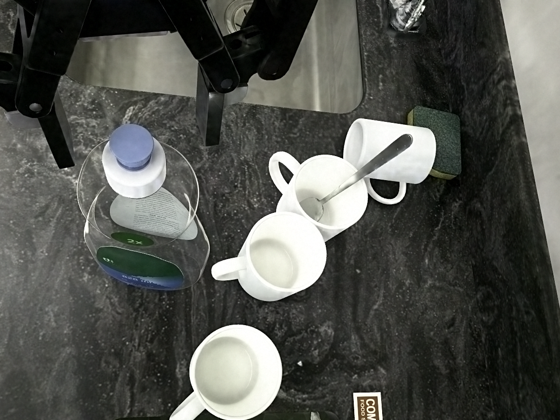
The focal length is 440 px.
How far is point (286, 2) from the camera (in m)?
0.157
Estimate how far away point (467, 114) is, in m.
0.574
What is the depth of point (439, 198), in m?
0.568
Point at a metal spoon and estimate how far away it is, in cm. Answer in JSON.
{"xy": [312, 210], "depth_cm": 49.1}
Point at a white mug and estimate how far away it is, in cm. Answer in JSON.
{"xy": [286, 244], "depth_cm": 49.1}
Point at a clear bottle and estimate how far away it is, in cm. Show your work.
Pixel: (131, 243)
Edges: (86, 219), (199, 198)
Apparent span = √((199 - 86)² + (219 - 198)²) = 115 px
Real span ≈ 6.5 cm
Depth = focal length · real span / apparent span = 440 · 6.5 / 115 = 24.9 cm
